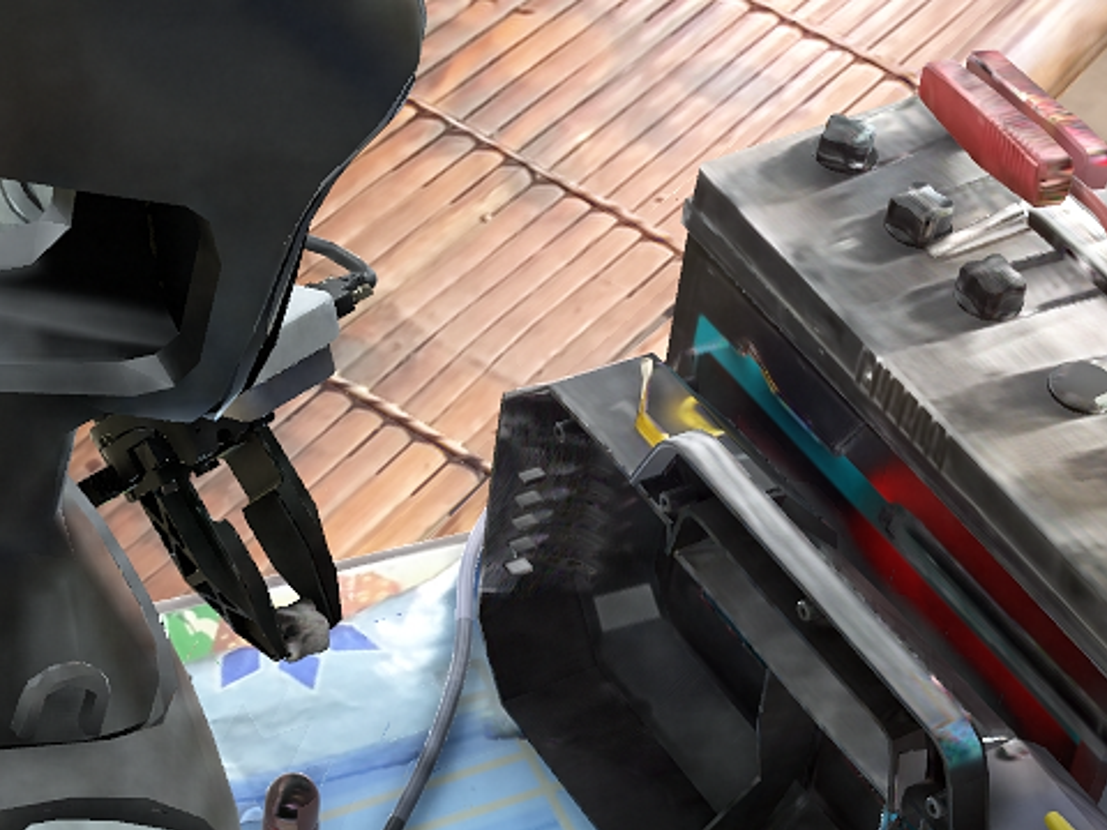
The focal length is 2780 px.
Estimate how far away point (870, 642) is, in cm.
83.8
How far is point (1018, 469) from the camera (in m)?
0.885
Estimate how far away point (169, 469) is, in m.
0.948
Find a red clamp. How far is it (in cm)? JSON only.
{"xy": [990, 93], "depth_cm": 96.2}
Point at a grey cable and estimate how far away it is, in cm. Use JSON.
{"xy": [453, 692], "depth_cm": 107.2}
